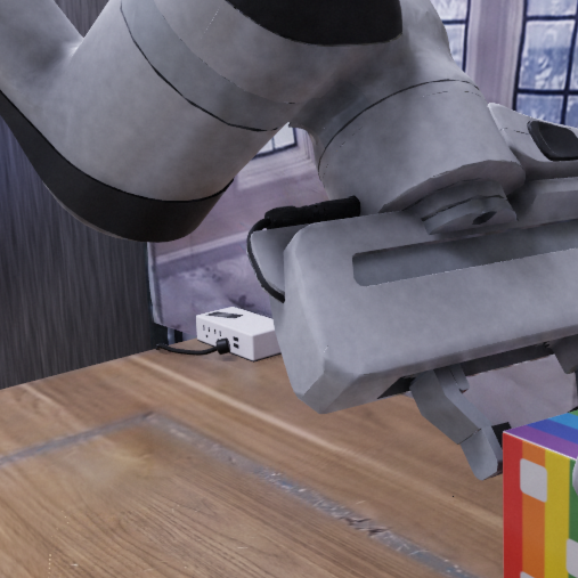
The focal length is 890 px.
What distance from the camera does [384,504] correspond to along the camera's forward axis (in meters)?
0.848

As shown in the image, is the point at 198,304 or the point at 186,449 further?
the point at 198,304

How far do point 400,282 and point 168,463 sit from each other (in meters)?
0.629

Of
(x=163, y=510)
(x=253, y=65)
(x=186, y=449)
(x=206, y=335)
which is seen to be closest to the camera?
(x=253, y=65)

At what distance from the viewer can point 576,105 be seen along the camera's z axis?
2.793 feet

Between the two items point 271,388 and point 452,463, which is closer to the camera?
point 452,463

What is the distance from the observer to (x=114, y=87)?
1.271ft

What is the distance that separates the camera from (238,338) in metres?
1.274

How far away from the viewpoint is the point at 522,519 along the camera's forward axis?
35.1 centimetres

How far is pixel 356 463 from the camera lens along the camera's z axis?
36.84 inches

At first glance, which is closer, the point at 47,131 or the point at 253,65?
the point at 253,65

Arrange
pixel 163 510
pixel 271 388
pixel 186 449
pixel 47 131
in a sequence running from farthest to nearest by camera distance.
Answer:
pixel 271 388 → pixel 186 449 → pixel 163 510 → pixel 47 131

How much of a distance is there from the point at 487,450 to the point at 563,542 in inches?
1.86

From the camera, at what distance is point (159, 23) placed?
0.365m

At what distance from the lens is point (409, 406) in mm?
1083

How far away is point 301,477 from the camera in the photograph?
909 millimetres

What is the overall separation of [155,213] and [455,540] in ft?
1.595

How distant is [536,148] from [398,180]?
0.077 m

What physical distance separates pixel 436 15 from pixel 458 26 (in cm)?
52.5

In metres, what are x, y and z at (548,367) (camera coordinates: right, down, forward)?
(0.274, 0.083, 0.945)

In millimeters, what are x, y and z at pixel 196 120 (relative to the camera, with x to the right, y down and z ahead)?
(-39, -72, 384)

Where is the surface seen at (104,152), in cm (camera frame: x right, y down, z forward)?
(-8.3, -6.1, 40.4)

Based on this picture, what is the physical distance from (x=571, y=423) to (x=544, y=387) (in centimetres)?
62.2
